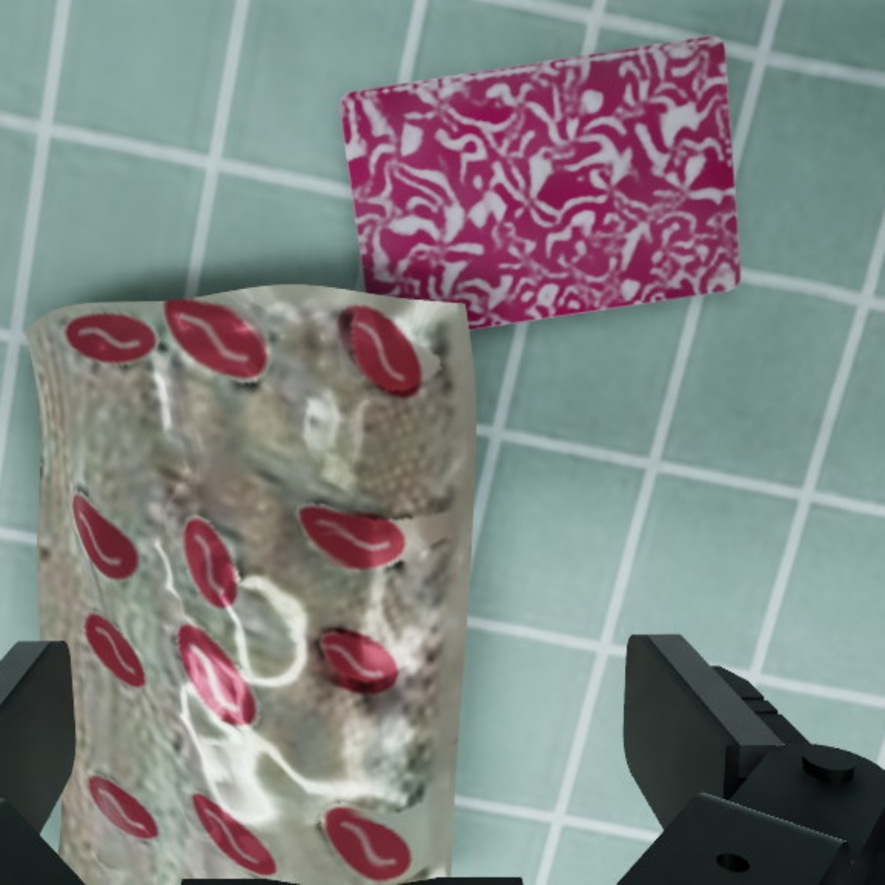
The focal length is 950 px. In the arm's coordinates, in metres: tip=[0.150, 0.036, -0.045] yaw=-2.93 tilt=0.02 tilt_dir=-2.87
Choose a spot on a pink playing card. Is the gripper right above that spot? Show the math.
Pink playing card: at (449, 168)
Where the gripper would land: (341, 599)
Offset right in the picture ~ 0.026 m
Offset up in the picture ~ 0.088 m
Picture right, in the arm's axes = (cos(yaw), sin(yaw)) = (cos(-2.93), sin(-2.93)) = (-0.978, -0.210)
Picture up, in the arm's axes = (-sin(yaw), cos(yaw)) = (0.210, -0.978)
Move = offset right * picture right + offset up * picture up = 0.026 * (-0.978, -0.210) + 0.088 * (0.210, -0.978) = (-0.007, -0.092) m
Target = tip + move = (0.150, 0.036) + (-0.007, -0.092) = (0.143, -0.056) m
Distance to move = sqrt((-0.007)**2 + (-0.092)**2) = 0.092 m
Lined up (within 0.02 m)? 0.092 >= 0.02, so no
